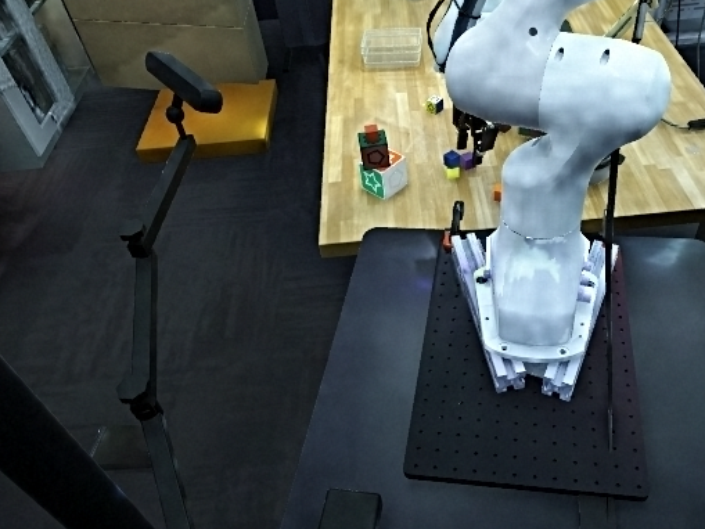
> Identify the one closer to the camera: the clear box @ x=381, y=42 or the multicoloured puzzle cube @ x=374, y=159.
multicoloured puzzle cube
> Estimate the camera's range to point x=434, y=292. Measure in m.
1.02
> Check: point x=406, y=148 nearer than 2 metres to camera? Yes or no?
yes
> I want to know how far point x=161, y=179 is from the camera. Measure in m.
0.89
> Point x=453, y=38 — depth? Measure in m.
1.02
> What's the z-distance of point x=371, y=143 from the camera? Measure in m.
1.24
